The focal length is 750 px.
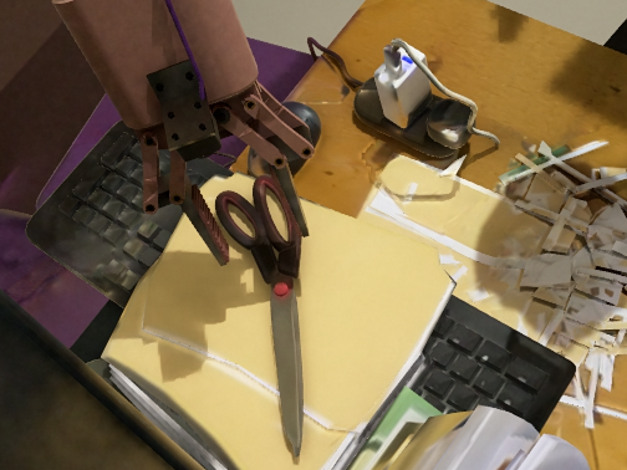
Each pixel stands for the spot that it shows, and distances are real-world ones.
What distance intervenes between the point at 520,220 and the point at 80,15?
0.431m

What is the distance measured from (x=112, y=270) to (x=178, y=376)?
123 millimetres

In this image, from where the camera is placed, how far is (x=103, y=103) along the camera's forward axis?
1272 millimetres

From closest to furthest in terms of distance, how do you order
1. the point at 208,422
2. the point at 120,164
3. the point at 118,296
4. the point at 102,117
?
the point at 208,422 < the point at 118,296 < the point at 120,164 < the point at 102,117

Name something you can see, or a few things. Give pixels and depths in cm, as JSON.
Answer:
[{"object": "yellow sheet", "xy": [437, 209], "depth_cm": 70.7}, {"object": "white usb cable", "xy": [390, 54], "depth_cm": 64.6}]

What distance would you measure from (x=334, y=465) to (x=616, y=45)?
993 mm

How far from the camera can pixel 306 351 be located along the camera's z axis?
1.753 feet

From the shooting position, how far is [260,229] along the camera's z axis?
57.7cm

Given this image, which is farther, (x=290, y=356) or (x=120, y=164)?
(x=120, y=164)

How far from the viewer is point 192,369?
0.553 metres

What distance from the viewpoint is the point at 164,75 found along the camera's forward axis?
1.389ft

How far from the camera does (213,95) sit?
437 mm

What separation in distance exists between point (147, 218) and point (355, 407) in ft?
0.849

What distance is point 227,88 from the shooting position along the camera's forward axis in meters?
0.436

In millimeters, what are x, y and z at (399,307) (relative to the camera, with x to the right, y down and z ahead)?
(62, 52, 532)

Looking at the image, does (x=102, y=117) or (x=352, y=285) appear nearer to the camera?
(x=352, y=285)

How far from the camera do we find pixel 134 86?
0.428 meters

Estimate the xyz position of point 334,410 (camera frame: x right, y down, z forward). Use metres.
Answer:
(0.014, 0.121, 0.509)
